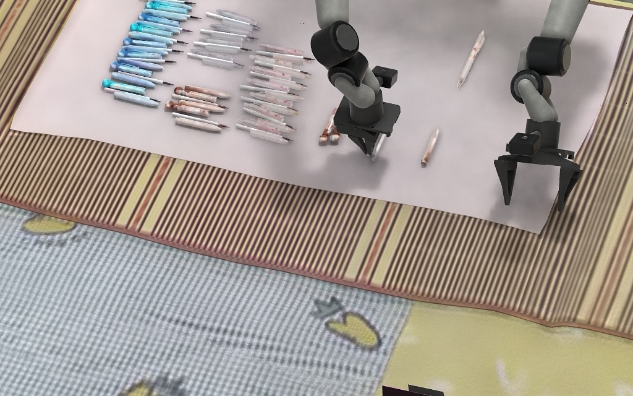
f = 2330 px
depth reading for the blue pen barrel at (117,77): 4.2m
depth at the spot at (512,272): 3.8m
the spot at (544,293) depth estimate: 3.8m
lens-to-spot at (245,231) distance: 4.0m
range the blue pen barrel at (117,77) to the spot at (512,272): 0.8m
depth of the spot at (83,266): 3.9m
